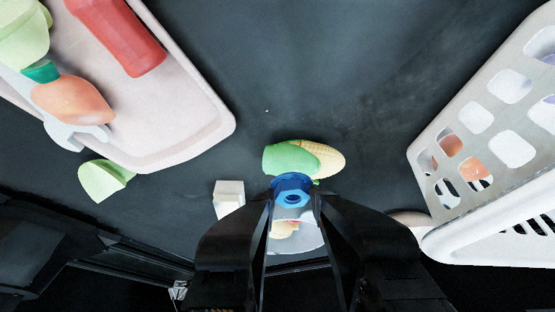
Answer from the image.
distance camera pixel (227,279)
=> 6.6 centimeters
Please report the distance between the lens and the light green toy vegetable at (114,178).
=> 21.0 centimeters
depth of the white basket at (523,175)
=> 11.2 centimeters
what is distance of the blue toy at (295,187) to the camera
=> 13.6 centimeters
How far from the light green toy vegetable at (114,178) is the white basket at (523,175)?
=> 33.3 centimeters
